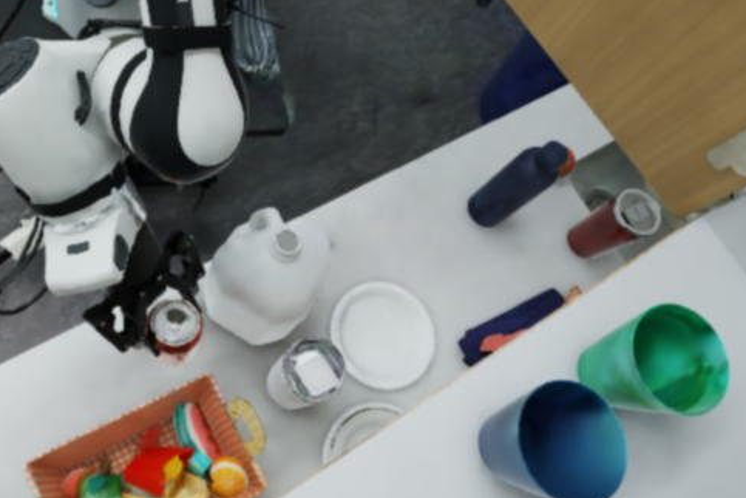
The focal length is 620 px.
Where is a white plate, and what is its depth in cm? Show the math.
Pixel: (399, 339)
Opposite edges: (344, 296), (421, 374)
Span in the image = √((421 - 344)² + (374 - 296)²) = 110 px
Real span ≈ 17.8 cm
Distance from the camera = focal length · real span / span in the image = 620 · 17.8 / 110 = 100.3 cm
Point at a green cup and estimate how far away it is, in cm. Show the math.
Pixel: (688, 358)
Opposite edges: (649, 411), (660, 304)
Span in the image = √((660 - 649)² + (411 - 304)²) = 108 px
Real span ≈ 7.8 cm
Distance from the camera = focal length · real span / span in the image = 620 · 7.8 / 108 = 44.8 cm
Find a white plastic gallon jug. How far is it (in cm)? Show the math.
Pixel: (278, 265)
Opposite edges: (219, 248), (313, 303)
Span in the image = √((313 - 219)² + (303 - 248)²) = 109 px
Real span ≈ 14.4 cm
Distance from the camera = focal length · real span / span in the image = 620 · 14.4 / 109 = 81.9 cm
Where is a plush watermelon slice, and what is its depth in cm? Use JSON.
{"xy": [198, 433], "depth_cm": 86.4}
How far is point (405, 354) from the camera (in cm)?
102.9
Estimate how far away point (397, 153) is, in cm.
218.3
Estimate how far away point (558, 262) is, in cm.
115.1
